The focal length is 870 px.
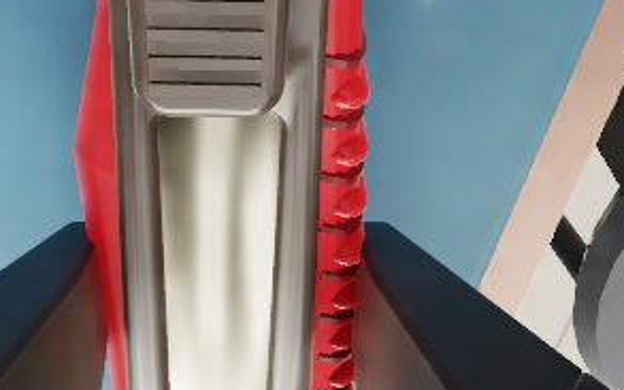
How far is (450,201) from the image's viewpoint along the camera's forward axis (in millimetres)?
127

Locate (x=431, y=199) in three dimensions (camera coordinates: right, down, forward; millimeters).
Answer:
(17, 1, 126)

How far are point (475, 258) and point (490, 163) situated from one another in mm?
18

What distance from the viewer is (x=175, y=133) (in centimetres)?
7.8

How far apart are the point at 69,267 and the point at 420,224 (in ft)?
0.203

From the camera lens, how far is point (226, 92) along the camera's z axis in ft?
0.229

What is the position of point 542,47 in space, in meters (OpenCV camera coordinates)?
(0.029, -0.019, 0.113)

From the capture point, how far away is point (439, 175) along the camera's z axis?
0.124 m

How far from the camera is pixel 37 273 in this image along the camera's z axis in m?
0.079

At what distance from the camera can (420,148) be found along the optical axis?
0.121m

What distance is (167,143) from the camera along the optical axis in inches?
3.09

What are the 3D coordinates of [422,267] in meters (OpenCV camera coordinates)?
(0.010, 0.007, 0.083)

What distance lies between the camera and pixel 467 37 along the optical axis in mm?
111

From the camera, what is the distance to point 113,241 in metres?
0.085
